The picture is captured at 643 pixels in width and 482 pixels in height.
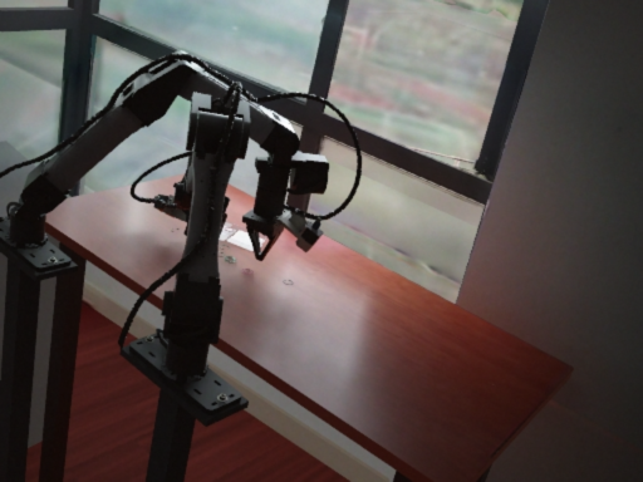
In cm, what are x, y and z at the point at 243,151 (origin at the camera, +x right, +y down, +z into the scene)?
(-11.9, -13.7, 123.7)

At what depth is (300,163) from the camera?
59.86 inches

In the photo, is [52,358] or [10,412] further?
[52,358]

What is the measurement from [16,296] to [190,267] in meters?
0.496

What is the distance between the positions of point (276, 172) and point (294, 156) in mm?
48

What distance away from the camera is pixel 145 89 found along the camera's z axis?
1.375 metres

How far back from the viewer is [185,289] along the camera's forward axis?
1.199 meters

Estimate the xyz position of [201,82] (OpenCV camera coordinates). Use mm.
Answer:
(-207, -274, 1404)

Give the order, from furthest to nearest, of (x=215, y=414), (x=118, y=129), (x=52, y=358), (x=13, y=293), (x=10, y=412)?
(x=52, y=358) → (x=10, y=412) → (x=13, y=293) → (x=118, y=129) → (x=215, y=414)

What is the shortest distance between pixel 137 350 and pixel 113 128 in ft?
1.319

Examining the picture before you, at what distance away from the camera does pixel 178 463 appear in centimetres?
132.2

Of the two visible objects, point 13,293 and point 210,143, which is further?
point 13,293

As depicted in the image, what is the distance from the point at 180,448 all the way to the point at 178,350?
0.644ft

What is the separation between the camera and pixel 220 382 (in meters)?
1.247

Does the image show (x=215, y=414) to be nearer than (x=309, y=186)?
Yes

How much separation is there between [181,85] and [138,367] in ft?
1.569

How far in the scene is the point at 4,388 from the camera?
5.354 ft

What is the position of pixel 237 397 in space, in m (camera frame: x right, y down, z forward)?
(-0.126, 0.235, 1.223)

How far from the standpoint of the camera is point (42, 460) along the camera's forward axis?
1.924m

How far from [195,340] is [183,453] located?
0.226 meters

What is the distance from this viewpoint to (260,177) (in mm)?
1534

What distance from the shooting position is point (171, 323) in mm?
1220

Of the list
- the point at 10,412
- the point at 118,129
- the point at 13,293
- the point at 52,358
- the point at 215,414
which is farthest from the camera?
the point at 52,358
